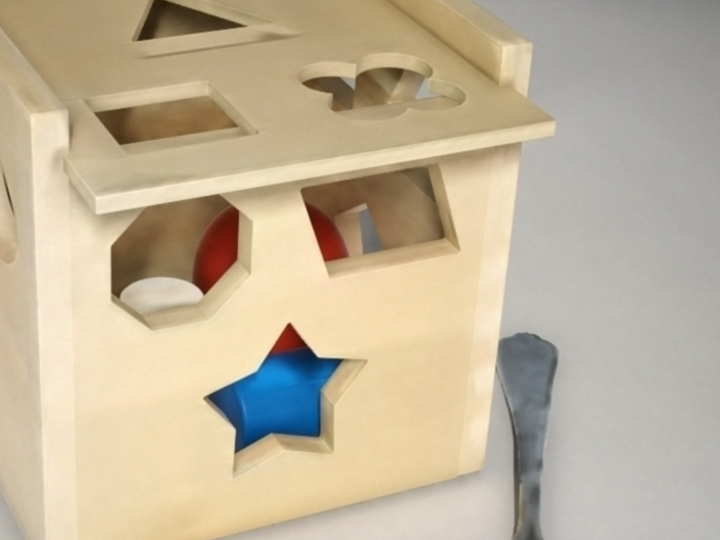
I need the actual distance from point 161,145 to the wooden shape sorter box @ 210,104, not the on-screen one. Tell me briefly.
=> That's roughly 150mm.
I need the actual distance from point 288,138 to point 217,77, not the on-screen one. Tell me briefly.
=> That's roughly 41mm.
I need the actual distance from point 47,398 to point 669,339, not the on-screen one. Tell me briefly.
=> That's roughly 252mm.
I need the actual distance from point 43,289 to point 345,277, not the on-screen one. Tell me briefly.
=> That's roughly 87mm.
